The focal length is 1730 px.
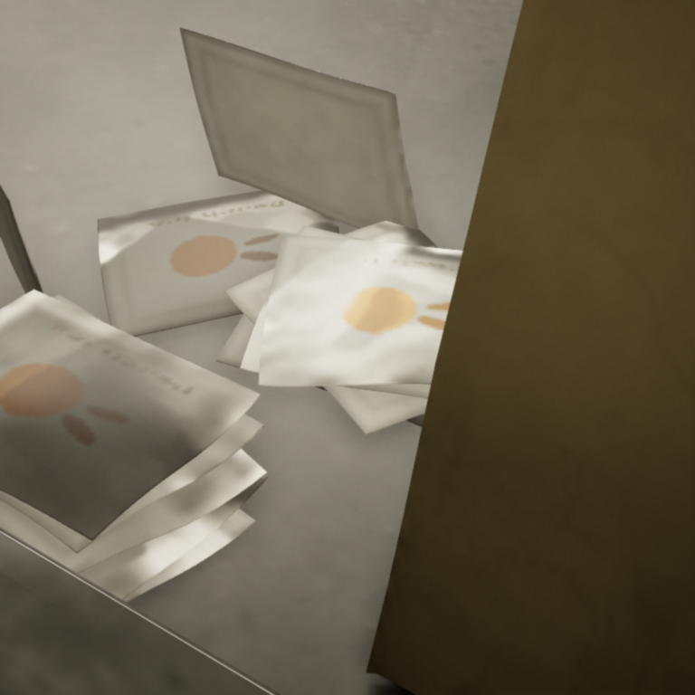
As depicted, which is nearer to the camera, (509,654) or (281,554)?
(509,654)

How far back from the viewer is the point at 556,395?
0.264 m

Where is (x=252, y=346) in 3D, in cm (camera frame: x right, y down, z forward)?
(-2.0, 0.0, 37.0)

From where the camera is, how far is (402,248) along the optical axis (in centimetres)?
39.2

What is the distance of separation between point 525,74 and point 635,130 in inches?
0.69

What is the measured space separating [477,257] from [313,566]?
0.105 metres

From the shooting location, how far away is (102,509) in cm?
31.5

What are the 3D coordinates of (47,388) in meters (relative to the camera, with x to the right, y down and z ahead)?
(-0.058, 0.008, 0.334)

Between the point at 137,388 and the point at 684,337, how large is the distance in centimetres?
12.9

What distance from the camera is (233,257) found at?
0.408m

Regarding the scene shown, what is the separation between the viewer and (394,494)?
0.358 meters

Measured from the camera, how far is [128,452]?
1.065 feet

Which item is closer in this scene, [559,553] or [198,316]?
[559,553]

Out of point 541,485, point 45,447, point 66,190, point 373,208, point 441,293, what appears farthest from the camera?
point 66,190

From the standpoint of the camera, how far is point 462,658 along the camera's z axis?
306mm

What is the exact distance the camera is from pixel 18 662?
0.203 metres

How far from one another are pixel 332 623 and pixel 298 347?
0.062 meters

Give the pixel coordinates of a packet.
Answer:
[308, 157]
